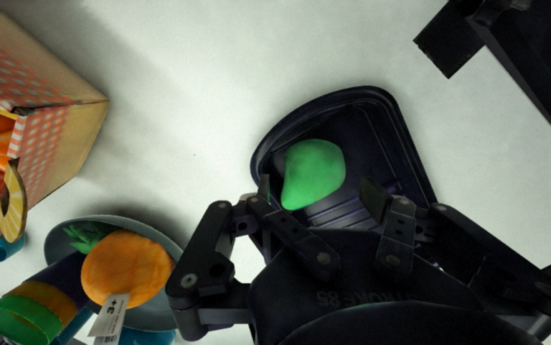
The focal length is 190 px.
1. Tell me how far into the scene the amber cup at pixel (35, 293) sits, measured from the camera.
0.23m
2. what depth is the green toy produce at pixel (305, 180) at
0.17m
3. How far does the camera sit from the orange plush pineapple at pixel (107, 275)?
0.21m
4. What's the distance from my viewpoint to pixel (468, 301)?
0.07m
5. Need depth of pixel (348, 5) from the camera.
0.17m
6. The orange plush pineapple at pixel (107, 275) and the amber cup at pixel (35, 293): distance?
0.11m
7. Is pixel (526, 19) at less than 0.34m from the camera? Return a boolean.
true
